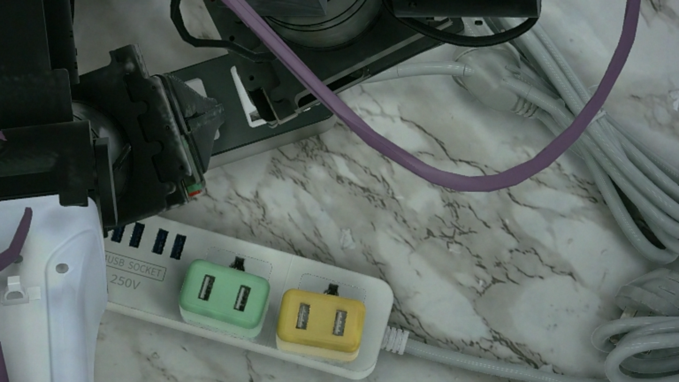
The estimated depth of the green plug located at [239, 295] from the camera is 1.26 m.
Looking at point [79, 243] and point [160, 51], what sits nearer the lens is point [79, 243].
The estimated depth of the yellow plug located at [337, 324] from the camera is 1.26 m.
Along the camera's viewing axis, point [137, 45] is 1.24 m out.
